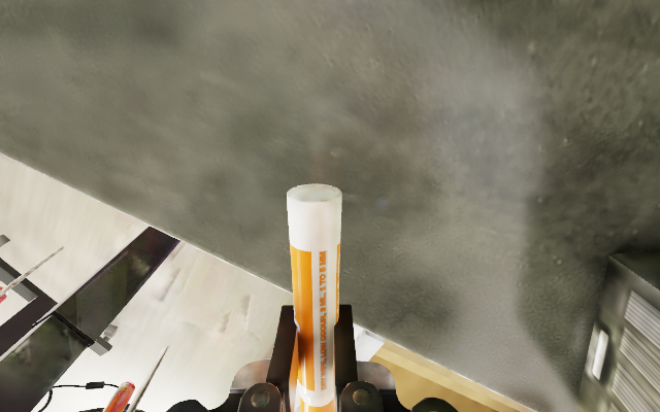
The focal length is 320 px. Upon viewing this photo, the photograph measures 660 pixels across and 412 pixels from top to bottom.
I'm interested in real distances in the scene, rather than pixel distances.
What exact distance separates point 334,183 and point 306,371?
9.0 centimetres

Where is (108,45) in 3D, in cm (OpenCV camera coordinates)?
(-10.1, -7.3, 14.7)

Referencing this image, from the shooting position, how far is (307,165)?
0.168 meters

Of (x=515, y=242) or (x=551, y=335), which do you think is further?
(x=551, y=335)

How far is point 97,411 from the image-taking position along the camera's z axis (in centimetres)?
47.8

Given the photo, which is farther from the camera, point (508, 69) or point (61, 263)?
point (61, 263)

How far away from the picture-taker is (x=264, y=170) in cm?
17.0

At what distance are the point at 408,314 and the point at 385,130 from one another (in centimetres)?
11.9

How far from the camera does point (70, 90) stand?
0.155 m

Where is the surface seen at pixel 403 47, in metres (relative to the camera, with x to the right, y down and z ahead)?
(0.033, -0.071, 0.146)

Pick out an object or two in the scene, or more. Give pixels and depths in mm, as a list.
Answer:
- orange marker (323,260): 106 mm

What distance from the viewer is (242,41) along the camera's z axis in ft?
0.478

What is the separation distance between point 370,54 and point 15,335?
149.4 cm

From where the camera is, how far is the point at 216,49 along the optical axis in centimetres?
14.7

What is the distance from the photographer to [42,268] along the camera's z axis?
49.05 inches

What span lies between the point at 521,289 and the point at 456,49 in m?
0.146

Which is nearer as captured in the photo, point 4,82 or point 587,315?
point 4,82

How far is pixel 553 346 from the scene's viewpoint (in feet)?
0.710
